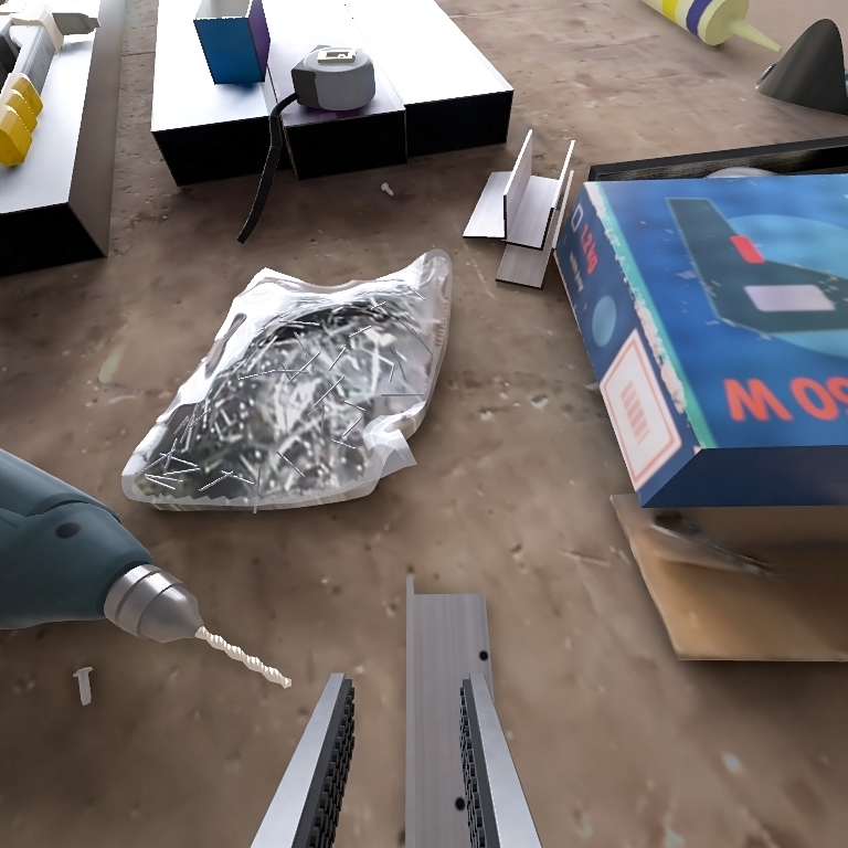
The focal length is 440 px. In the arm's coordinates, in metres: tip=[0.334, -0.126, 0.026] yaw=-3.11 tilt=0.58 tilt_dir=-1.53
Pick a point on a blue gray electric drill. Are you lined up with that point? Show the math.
Blue gray electric drill: at (93, 568)
Where the gripper would land: (408, 712)
Error right in the image ~ -0.117 m
Error up in the image ~ 0.045 m
Image right, in the arm's axes = (cos(yaw), sin(yaw)) = (cos(-3.11), sin(-3.11)) = (-1.000, -0.032)
Image up, in the arm's axes = (-sin(yaw), cos(yaw)) = (0.032, -1.000)
Move = error right * image right + error up * image up = -0.117 * (-1.000, -0.032) + 0.045 * (0.032, -1.000) = (0.118, -0.041) m
New position = tip + move = (0.334, -0.126) + (0.118, -0.041) = (0.452, -0.167) m
Length of the move = sqrt(0.118**2 + (-0.041)**2) = 0.125 m
Lined up (within 0.02 m)? 0.125 >= 0.02, so no
